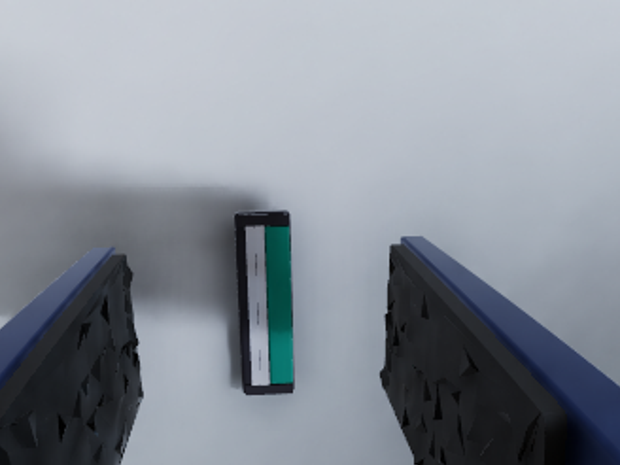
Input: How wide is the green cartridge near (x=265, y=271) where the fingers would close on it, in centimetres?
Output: Around 1.1 centimetres
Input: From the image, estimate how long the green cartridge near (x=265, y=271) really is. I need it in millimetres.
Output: Around 38 millimetres
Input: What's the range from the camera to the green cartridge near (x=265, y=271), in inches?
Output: Around 4.3 inches
